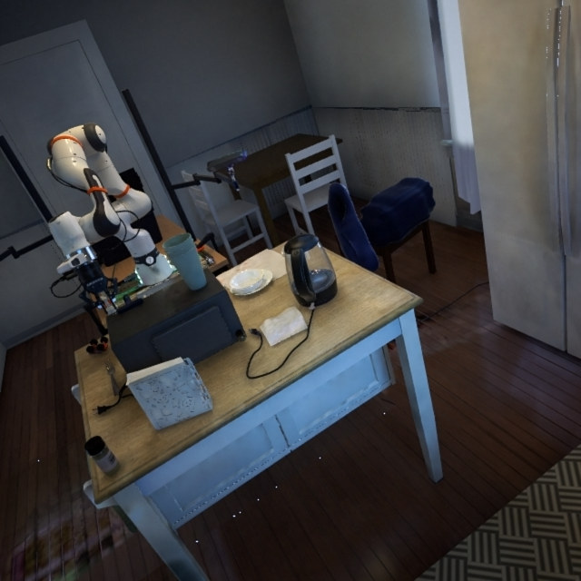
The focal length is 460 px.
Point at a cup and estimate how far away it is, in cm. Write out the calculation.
Location: (171, 243)
Endpoints: (164, 249), (191, 236)
Size in pixels = √((191 − 164)² + (249 − 236)²) = 30 px
Physical size ≈ 8.7 cm
Distance = focal length × physical size ÷ size in pixels = 460 × 8.7 ÷ 30 = 133.4 cm
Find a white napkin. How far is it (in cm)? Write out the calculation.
Location: (282, 324)
Endpoints: (264, 334), (302, 315)
Size in pixels = √((302 − 264)² + (334 − 315)²) = 42 px
Physical size ≈ 13.6 cm
Distance = focal length × physical size ÷ size in pixels = 460 × 13.6 ÷ 42 = 149.0 cm
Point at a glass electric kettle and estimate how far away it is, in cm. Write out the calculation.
Location: (304, 286)
Endpoints: (292, 237), (323, 301)
Size in pixels = √((323 − 292)² + (301 − 237)²) = 71 px
Physical size ≈ 22.9 cm
Distance = focal length × physical size ÷ size in pixels = 460 × 22.9 ÷ 71 = 148.4 cm
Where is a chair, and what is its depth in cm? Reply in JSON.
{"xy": [408, 219], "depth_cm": 266.6}
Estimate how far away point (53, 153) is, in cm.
161.4
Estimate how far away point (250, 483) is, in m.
2.119
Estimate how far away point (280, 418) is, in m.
1.610
